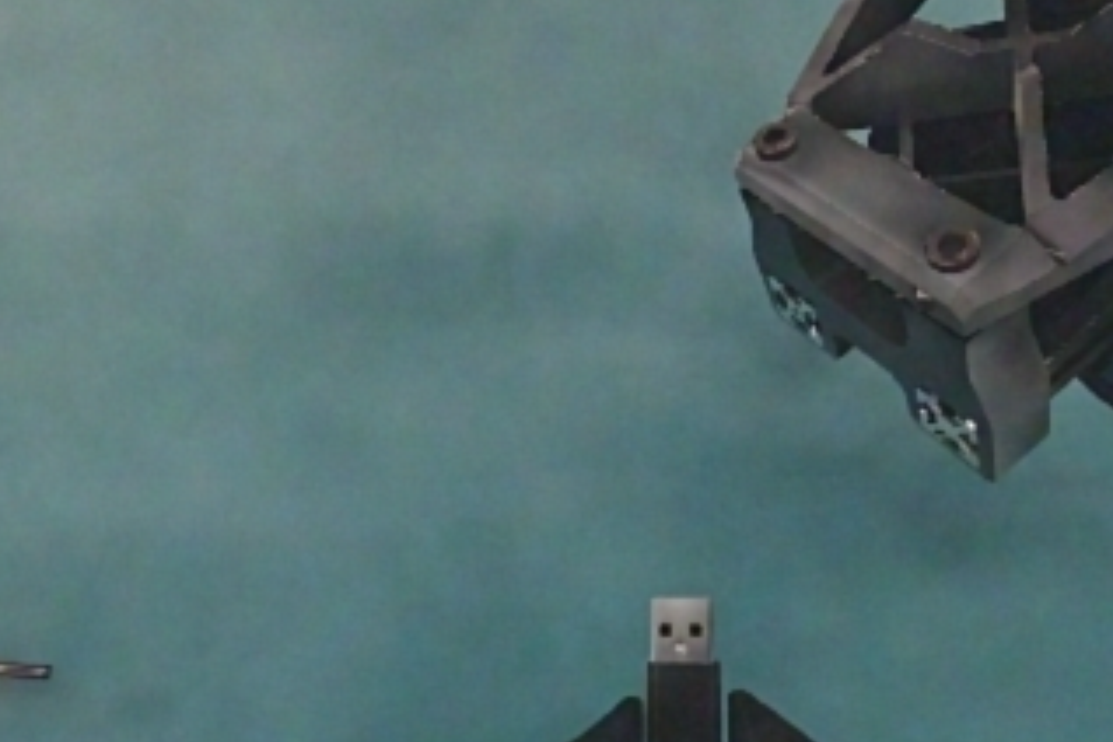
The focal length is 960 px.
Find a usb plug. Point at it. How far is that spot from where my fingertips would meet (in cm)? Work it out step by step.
Where the fingertips would meet: at (682, 741), depth ≈ 18.4 cm
Usb plug: at (684, 684), depth ≈ 18.1 cm
Ahead = object depth - fingertip depth = 18.1 - 18.4 = -0.3 cm
Right of the fingertips ≈ 0.0 cm
Down from the fingertips ≈ -1.2 cm
Straight-line distance = sqrt(ahead^2 + right^2 + down^2) = sqrt((-0.3)^2 + 0.0^2 + (-1.2)^2) = 1.2 cm
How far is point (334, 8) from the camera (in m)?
0.291
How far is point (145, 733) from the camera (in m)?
0.241
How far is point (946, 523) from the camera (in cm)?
25.3
